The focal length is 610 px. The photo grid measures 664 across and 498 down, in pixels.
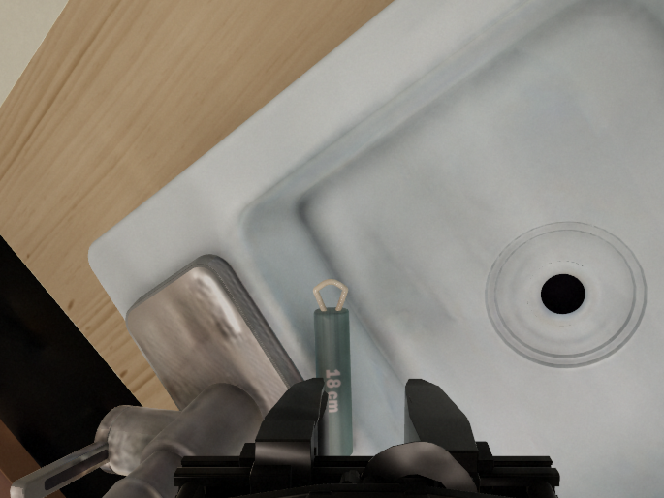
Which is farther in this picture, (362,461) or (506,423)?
(506,423)

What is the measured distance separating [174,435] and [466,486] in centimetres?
11.1

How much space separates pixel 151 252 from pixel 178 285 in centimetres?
2.2

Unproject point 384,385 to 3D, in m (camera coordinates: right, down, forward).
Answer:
(0.024, 0.063, 0.278)

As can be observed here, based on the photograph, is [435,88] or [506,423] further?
[506,423]

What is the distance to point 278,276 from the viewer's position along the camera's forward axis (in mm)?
254

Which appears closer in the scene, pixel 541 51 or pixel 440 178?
pixel 541 51

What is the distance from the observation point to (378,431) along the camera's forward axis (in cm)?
25.3

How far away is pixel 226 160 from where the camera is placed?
0.231 m

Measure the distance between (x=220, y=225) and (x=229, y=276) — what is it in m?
0.020

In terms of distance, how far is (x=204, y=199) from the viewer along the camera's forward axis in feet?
0.784

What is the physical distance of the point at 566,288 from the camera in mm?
274

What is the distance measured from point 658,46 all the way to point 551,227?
78mm

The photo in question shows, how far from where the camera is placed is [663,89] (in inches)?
8.80

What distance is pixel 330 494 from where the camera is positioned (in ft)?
0.452

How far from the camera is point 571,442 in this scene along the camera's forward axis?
0.270 m

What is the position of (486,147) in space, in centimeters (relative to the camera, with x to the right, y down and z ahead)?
(6.5, -4.2, 25.3)
